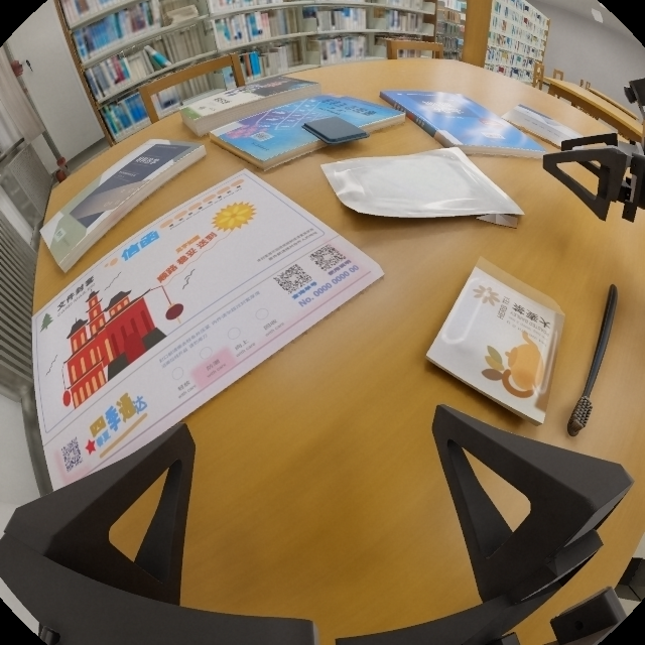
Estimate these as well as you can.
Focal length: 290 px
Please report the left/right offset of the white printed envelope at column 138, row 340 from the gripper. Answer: 5.3 in to the left, more or less.
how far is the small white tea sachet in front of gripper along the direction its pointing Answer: The small white tea sachet: 2.3 in.
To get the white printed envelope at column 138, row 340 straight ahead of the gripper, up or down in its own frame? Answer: It's down in the gripper's frame.
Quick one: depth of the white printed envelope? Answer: Roughly 7.9 in from the viewpoint.
